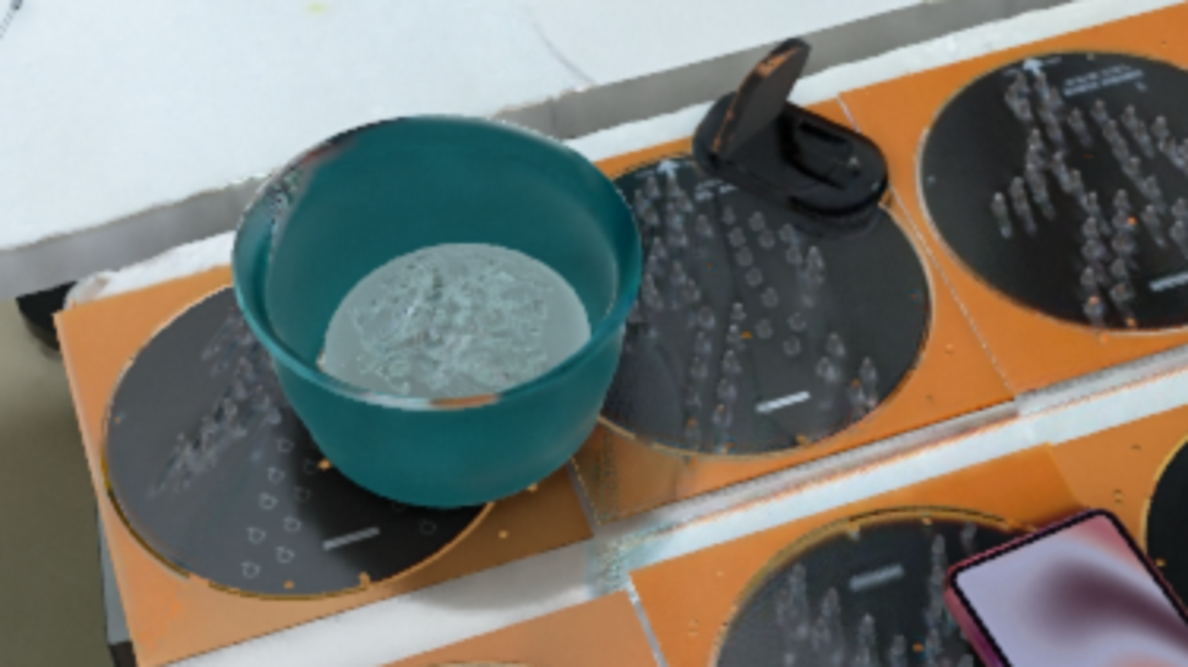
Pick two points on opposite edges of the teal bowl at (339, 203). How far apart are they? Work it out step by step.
Actual span: about 18.0 cm
Edges: (363, 125), (550, 474)
Span in the image = sqrt((550 - 363)^2 + (474 - 125)^2) = 396 px
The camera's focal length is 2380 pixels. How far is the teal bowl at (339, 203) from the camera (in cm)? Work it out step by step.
Distance from the camera = focal length * actual span / span in the image = 2380 * 18.0 / 396 = 108.2 cm
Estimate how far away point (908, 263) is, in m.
1.143
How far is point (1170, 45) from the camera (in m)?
1.241
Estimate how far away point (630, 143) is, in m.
1.204
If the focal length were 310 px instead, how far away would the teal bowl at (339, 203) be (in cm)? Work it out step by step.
Distance from the camera = focal length * actual span / span in the image = 310 * 18.0 / 396 = 14.1 cm
